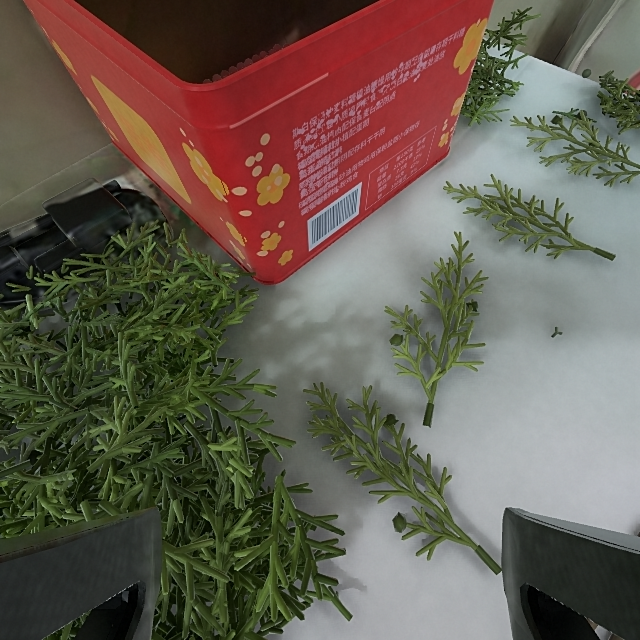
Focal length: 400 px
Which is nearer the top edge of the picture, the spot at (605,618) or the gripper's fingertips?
the gripper's fingertips
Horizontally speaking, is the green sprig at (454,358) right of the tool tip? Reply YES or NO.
YES
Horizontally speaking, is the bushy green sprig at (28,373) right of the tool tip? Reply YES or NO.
NO
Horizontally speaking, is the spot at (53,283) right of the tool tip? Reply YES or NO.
NO
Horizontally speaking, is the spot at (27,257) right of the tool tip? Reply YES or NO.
NO
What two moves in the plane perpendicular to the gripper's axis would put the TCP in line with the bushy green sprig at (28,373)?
0.127m to the left and 0.011m up
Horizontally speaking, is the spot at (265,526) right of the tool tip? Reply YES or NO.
NO
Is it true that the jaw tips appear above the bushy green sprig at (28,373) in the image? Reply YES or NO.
NO
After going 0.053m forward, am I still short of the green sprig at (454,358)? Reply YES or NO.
YES
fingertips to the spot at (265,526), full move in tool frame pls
0.020m to the left, 0.035m down and 0.068m forward
